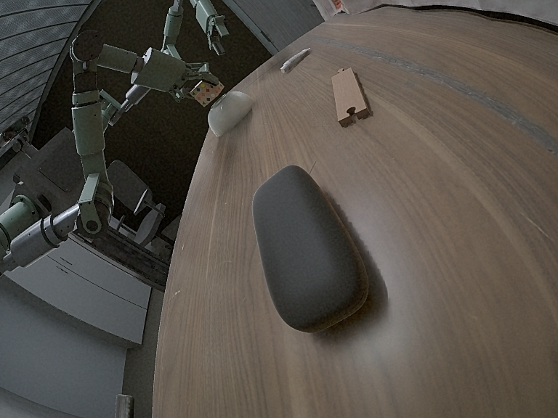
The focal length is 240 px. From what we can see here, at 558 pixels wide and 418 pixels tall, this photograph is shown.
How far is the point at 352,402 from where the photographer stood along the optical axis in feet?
0.365

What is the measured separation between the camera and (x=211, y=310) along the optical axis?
0.242m

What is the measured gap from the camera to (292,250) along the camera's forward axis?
0.159 meters

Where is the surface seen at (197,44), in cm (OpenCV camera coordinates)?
(-70.4, -142.9, 169.9)

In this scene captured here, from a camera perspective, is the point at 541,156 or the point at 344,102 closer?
the point at 541,156

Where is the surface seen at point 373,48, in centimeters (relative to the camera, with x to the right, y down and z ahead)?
(17.6, -30.2, 36.4)

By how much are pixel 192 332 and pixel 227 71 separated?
7.224 ft

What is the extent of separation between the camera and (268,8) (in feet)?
5.281

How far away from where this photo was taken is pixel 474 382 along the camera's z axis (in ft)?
0.246

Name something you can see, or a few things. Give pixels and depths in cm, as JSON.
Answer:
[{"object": "wooden puzzle cube", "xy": [204, 98], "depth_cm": 55.7}, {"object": "black glasses case", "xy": [294, 228], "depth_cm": 16.9}, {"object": "white bowl", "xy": [235, 109], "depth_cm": 55.5}]

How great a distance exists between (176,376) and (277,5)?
2402 mm

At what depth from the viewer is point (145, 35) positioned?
1.552m

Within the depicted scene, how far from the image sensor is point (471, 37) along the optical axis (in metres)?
0.208

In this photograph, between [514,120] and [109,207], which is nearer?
[514,120]

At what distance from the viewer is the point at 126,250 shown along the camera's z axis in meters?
0.912

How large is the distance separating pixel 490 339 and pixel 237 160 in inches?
16.61

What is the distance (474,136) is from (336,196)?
14.2 cm

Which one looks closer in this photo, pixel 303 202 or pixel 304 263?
pixel 304 263
